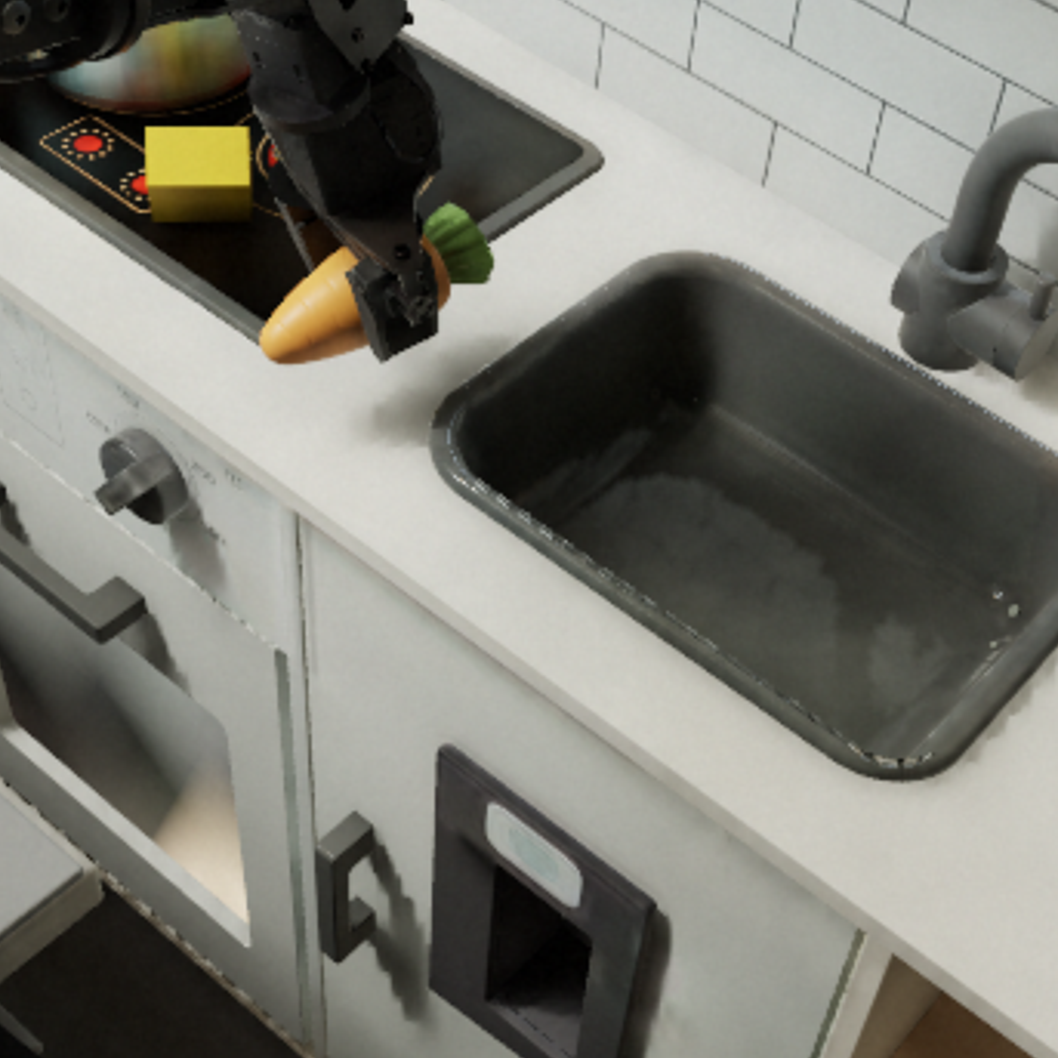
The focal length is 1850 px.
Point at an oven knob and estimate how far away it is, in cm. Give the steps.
Position in the image: (137, 464)
Edge pixels: (108, 438), (163, 521)
Span in pixels = √((163 - 108)² + (521 - 438)²) = 100 px
Real span ≈ 4.0 cm
Depth = focal length · real span / span in pixels = 1850 · 4.0 / 100 = 74.0 cm
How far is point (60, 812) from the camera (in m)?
1.111
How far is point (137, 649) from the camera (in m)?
0.888
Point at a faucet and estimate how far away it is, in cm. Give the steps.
Position in the image: (963, 331)
Edge pixels: (900, 271), (1003, 329)
Span in pixels = √((1003 - 900)² + (329 - 271)²) = 118 px
Real span ≈ 4.9 cm
Depth = focal length · real span / span in pixels = 1850 · 4.9 / 118 = 76.8 cm
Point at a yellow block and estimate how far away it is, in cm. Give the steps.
Position in the image: (205, 155)
Edge pixels: (148, 174), (252, 174)
Span in pixels = 252 - 148 = 104 px
Real span ≈ 4.1 cm
Depth = focal length · real span / span in pixels = 1850 · 4.1 / 104 = 72.9 cm
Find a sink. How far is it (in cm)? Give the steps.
Position in the image: (794, 584)
Edge pixels: (548, 323), (1039, 671)
Span in pixels = √((1039 - 548)² + (671 - 323)²) = 602 px
Real span ≈ 24.1 cm
Depth = focal length · real span / span in pixels = 1850 · 24.1 / 602 = 74.1 cm
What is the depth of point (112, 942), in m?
1.148
